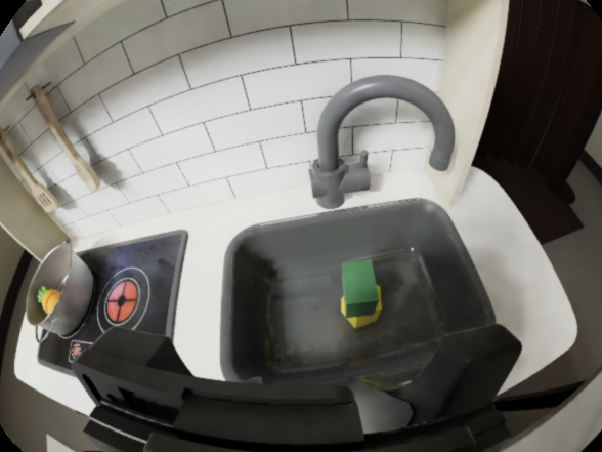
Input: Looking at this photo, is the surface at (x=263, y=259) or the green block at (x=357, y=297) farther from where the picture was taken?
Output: The surface at (x=263, y=259).
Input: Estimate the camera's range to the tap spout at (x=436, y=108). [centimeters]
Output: ~16.0 cm.
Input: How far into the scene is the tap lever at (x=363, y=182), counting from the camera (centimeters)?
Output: ~24.7 cm.
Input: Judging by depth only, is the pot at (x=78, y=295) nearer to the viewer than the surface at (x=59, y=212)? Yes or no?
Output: Yes.
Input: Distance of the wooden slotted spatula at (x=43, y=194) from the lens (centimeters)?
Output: ~21.3 cm.
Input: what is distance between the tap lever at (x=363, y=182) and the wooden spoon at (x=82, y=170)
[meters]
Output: ~0.323 m.
